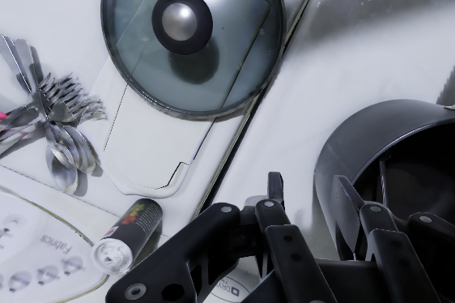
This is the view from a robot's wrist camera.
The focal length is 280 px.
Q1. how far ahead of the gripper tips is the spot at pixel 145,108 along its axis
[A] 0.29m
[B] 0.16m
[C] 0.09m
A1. [B] 0.16m

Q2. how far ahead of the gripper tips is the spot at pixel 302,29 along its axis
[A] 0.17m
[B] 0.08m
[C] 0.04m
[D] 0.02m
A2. [A] 0.17m

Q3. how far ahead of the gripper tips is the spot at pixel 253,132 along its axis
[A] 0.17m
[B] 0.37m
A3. [A] 0.17m

